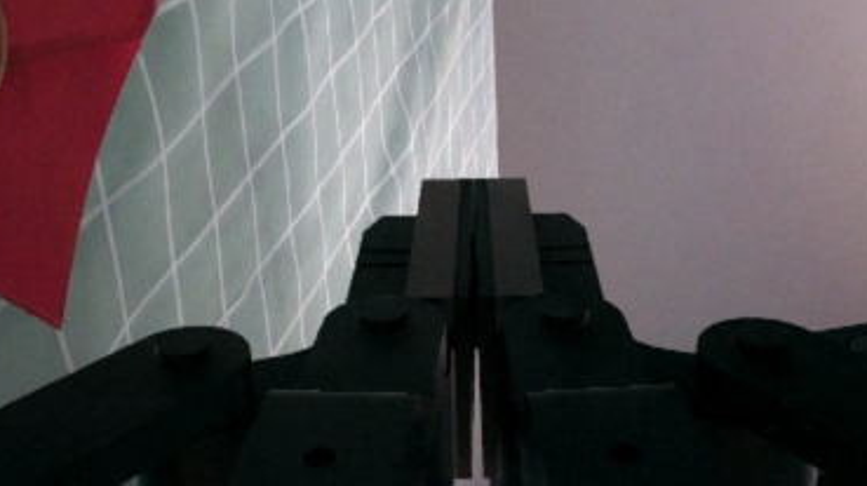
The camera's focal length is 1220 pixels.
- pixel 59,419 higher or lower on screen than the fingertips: lower
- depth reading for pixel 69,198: 35.4 cm
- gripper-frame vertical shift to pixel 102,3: 1.4 cm down
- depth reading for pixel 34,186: 33.4 cm
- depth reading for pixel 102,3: 35.7 cm
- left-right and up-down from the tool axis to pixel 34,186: 12.0 cm to the left, 5.6 cm down
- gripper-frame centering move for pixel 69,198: 11.7 cm to the left, 6.6 cm down
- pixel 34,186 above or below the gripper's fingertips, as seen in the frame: above
